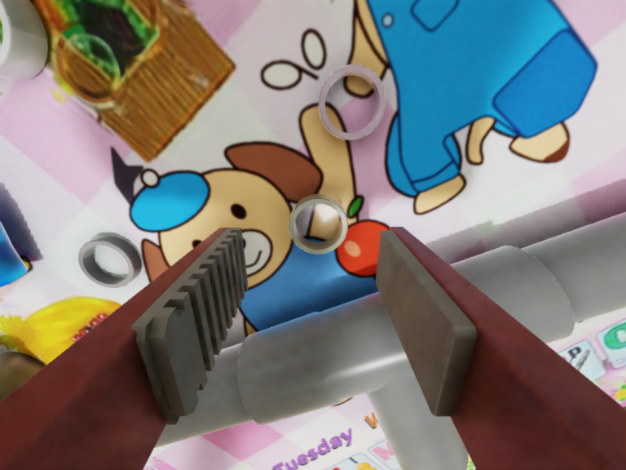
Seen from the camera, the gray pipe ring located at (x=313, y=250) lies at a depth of 105 millimeters.
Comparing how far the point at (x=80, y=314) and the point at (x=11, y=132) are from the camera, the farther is the point at (x=80, y=314).
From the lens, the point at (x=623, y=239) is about 85 millimeters away.
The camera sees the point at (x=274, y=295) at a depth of 123 millimeters.
